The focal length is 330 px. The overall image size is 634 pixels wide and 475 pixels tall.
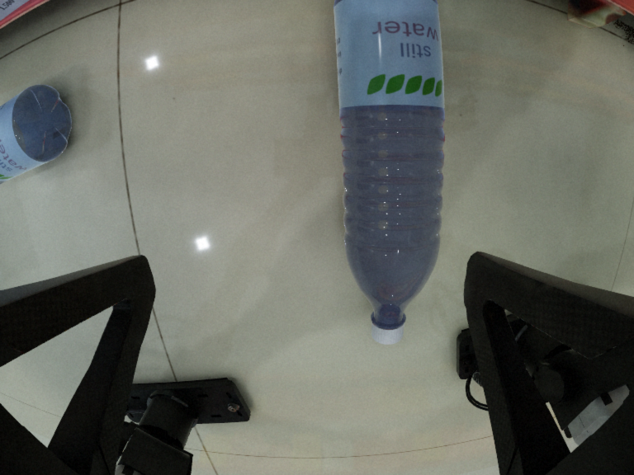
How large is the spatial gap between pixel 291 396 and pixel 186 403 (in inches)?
5.20

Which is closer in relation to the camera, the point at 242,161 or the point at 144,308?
the point at 144,308

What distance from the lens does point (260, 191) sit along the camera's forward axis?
283 millimetres

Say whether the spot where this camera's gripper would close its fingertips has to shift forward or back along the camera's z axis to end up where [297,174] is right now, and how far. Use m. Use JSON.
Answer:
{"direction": "forward", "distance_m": 0.189}

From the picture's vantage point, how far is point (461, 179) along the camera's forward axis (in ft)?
0.91

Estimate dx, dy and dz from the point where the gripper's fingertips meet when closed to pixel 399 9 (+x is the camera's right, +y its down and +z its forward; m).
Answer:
(0.055, -0.153, 0.076)

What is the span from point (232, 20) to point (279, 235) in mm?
201

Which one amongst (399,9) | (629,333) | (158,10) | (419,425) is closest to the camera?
(629,333)

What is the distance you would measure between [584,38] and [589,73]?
0.135 ft

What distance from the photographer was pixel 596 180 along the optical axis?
27.3cm

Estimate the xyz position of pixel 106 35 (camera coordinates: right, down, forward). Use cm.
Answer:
(-20.5, -19.7, 22.8)

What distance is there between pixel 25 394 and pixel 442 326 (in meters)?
0.76

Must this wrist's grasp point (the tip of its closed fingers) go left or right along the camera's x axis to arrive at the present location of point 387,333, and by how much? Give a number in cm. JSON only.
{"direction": "right", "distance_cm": 6.4}

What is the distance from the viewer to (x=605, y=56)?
8.82 inches

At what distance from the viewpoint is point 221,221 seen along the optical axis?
29.2 centimetres

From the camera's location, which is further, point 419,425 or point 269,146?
point 419,425

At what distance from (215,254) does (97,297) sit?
9.69 inches

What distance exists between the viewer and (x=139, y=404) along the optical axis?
1.185 feet

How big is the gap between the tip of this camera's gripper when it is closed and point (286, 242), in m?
0.21

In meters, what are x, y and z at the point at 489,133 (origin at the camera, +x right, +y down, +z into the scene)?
(0.161, -0.097, 0.263)

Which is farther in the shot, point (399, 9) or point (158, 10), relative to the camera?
point (158, 10)

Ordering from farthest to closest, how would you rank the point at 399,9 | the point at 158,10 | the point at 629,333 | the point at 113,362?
the point at 158,10 → the point at 399,9 → the point at 113,362 → the point at 629,333

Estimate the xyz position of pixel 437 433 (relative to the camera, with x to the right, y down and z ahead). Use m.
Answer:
(0.180, 0.291, 0.399)

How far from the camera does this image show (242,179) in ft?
0.92

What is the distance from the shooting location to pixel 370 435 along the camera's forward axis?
396mm

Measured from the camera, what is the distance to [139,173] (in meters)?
0.28

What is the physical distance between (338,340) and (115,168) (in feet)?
0.96
